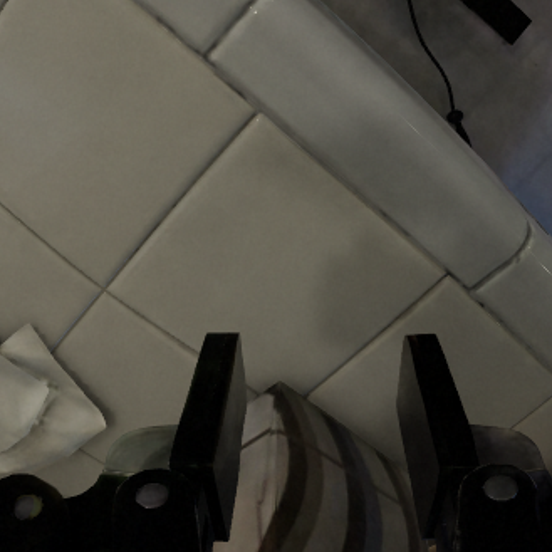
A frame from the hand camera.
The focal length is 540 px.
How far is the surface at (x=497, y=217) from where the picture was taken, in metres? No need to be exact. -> 0.22 meters
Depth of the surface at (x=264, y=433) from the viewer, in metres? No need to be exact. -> 0.24 meters
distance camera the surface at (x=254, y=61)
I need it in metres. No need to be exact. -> 0.19 meters
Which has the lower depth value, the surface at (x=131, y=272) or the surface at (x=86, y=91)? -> the surface at (x=86, y=91)
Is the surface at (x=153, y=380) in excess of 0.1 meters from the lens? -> yep
